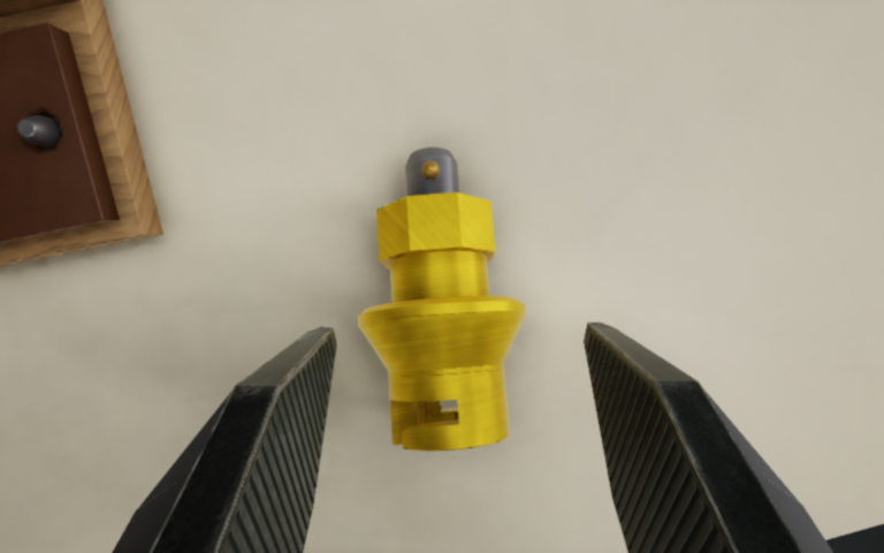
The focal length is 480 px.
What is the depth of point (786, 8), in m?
0.139
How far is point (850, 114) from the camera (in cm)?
14.2
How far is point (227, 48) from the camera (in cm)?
14.1
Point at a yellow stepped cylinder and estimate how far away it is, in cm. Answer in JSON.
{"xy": [428, 315], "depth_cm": 10.4}
